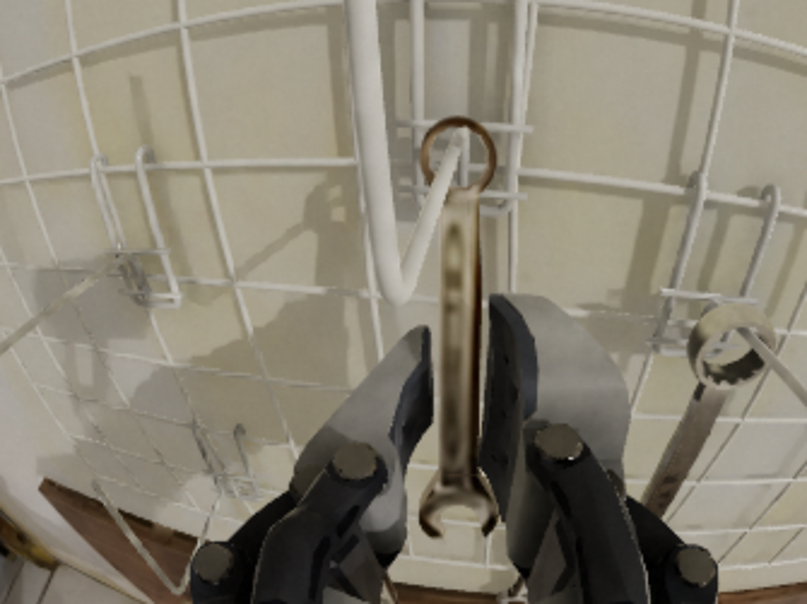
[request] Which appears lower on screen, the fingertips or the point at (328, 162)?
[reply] In the camera image, the fingertips appear lower than the point at (328, 162).
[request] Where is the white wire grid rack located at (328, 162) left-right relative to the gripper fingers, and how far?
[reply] I'd say 4.1 cm left.
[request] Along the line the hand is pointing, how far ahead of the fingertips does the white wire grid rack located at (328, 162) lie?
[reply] 4.8 cm ahead.
